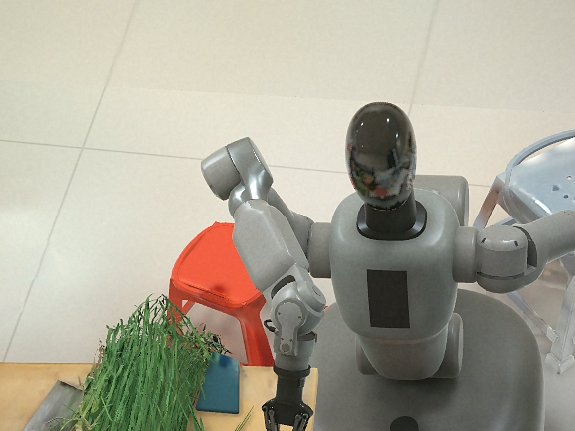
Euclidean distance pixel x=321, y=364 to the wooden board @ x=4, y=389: 89 centimeters
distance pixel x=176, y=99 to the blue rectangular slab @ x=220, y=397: 180 centimeters
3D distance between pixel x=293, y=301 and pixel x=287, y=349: 9 centimeters
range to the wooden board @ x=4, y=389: 457 centimeters
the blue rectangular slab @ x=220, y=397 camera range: 449 centimeters
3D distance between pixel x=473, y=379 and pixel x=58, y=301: 114 centimeters
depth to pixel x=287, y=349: 425 centimeters
